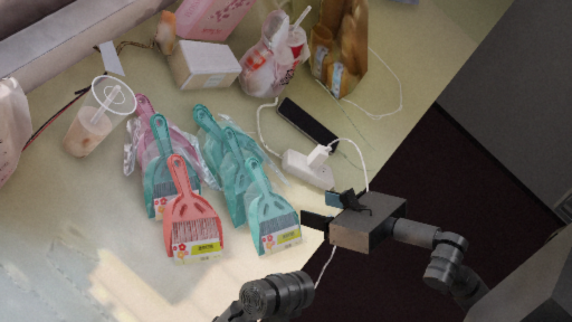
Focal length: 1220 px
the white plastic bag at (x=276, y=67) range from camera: 2.69 m
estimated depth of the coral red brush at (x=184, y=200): 2.26 m
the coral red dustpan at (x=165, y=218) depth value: 2.23 m
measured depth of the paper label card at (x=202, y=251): 2.26 m
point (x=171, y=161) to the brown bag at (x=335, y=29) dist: 0.89 m
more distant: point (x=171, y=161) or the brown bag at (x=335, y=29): the brown bag at (x=335, y=29)
